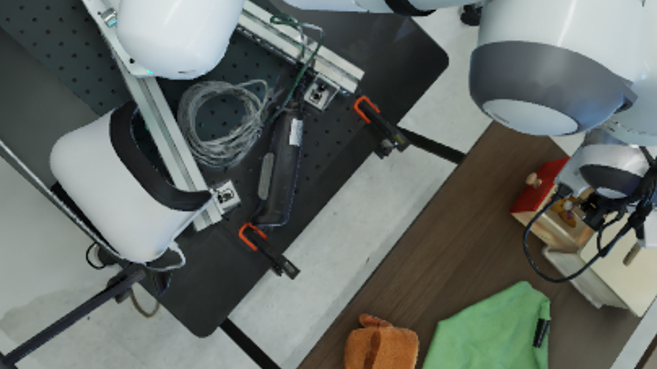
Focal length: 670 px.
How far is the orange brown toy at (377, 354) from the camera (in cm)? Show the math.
Actual size ≈ 11.4 cm
Edge pixels: (346, 344), (414, 367)
Size in pixels = sqrt((414 - 346)^2 + (367 - 344)^2) = 72 px
Depth = focal length * actual size / size in pixels = 670 * 11.4 / 72 = 106.1 cm
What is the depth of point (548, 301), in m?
1.18
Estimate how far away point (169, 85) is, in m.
1.00
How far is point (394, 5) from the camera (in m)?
0.49
